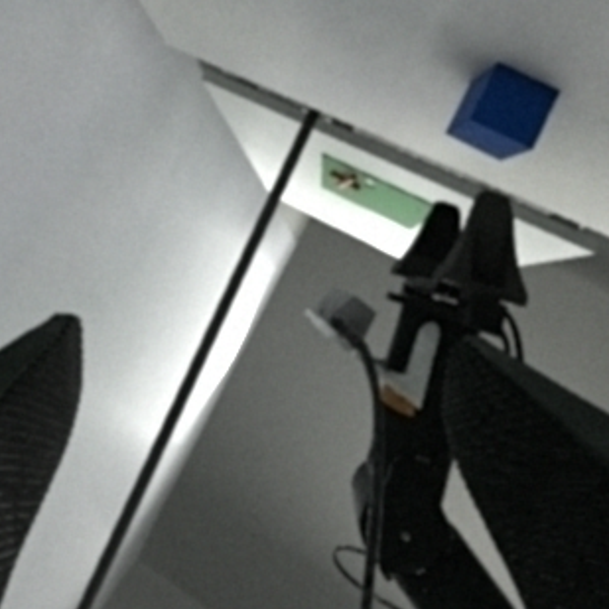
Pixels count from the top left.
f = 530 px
Question: Based on this photo, what's the distance between the blue cube at column 515, row 109 and the spot at column 422, row 523, in centimetres? Return JSON.
Answer: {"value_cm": 28.8}

Question: Which is further into the scene, the spot at column 302, row 136 or the spot at column 440, row 598? Return JSON.
Answer: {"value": "spot at column 302, row 136"}

Question: whats closer to the camera the spot at column 235, row 229 or the blue cube at column 515, row 109
Return JSON.
Answer: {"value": "blue cube at column 515, row 109"}

Question: Please report the distance between the lens and the spot at column 456, row 602. (Unit: centimetres) Return JSON.
Answer: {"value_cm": 41.7}

